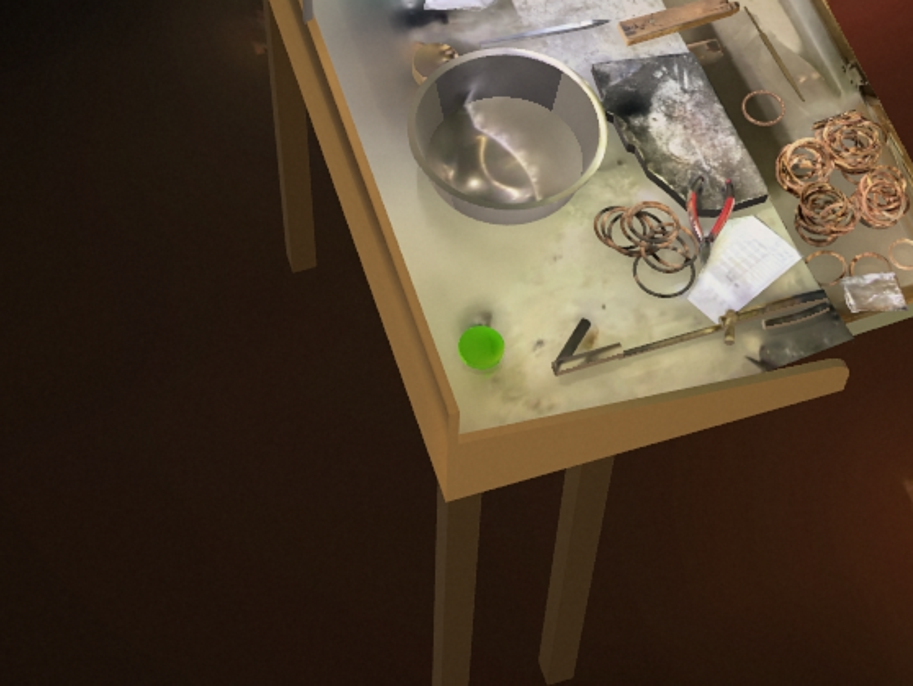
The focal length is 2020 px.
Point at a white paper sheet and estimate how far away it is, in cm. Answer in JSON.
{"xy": [748, 244], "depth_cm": 241.0}
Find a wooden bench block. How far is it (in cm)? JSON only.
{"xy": [642, 31], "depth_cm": 256.4}
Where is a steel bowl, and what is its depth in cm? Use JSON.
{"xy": [509, 136], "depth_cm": 248.5}
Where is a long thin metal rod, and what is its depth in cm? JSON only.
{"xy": [602, 356], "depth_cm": 230.7}
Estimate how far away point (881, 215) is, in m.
2.521
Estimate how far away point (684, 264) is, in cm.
237.5
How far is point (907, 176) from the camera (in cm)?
254.7
